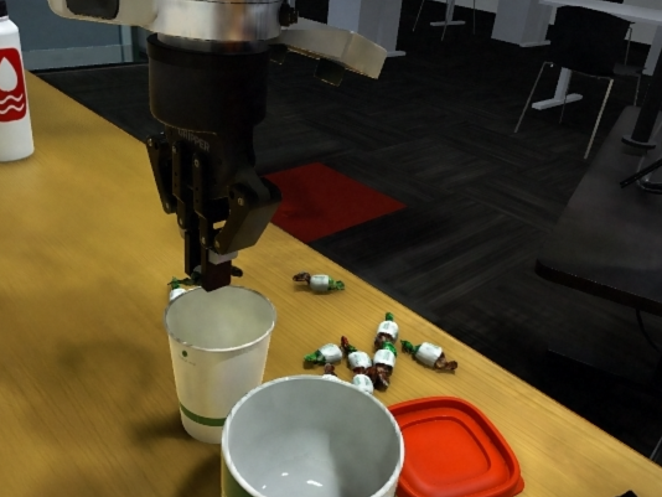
Prompt: I need to know if the white water bottle at column 6, row 120 is closer than 1700mm to the camera.
Response: Yes.

Prompt: Need depth of the white mug at column 277, row 445 from the camera. Answer in millimetres.
Response: 469

Prompt: Depth of the red lid at column 435, row 435 from the viewer in millimetres?
Response: 524

Prompt: Is the distance from the camera to the point at column 140, row 19 smaller than the distance from the camera to the point at column 661, row 374?
Response: Yes.

Prompt: Judge whether the point at column 155, row 378 lies more than 1000mm away from the camera.
Response: No.

Prompt: The white mug at column 277, row 445 to the white water bottle at column 6, row 120, how far in millimetres?
Response: 722

Prompt: At what distance from the camera does the point at column 81, row 417 appear in millimetres?
Response: 511

Prompt: Find the distance between the point at column 446, row 492 and the camera. Answer in millimetres.
Response: 471

